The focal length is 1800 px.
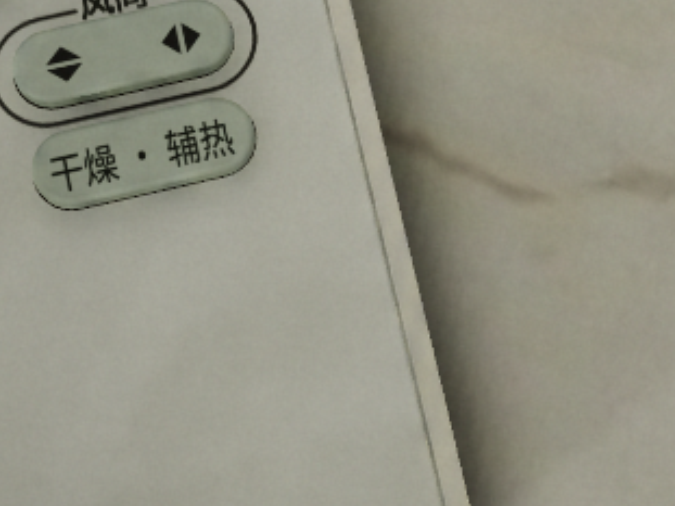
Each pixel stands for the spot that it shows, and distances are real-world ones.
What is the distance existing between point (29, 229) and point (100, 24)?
0.051 ft

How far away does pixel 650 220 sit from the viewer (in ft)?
0.476

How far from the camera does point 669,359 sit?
0.143 m

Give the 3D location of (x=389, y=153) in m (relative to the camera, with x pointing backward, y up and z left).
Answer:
(-0.147, 0.008, -0.004)

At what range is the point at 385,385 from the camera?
126 millimetres

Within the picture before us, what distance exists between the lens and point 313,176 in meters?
0.129

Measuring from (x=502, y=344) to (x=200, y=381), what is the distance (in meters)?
0.028

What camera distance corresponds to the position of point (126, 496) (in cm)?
12.5

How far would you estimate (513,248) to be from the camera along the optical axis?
0.145m

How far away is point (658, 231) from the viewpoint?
0.145 m

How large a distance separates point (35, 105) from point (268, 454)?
1.19 inches

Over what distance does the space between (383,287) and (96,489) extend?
0.94 inches

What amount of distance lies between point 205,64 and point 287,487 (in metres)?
0.031

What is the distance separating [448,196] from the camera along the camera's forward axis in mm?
146

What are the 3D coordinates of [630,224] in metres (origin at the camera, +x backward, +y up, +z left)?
(-0.145, 0.002, -0.024)

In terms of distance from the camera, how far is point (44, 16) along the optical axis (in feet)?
0.434

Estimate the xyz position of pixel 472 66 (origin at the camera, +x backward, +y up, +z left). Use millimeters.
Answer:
(-148, 15, -11)
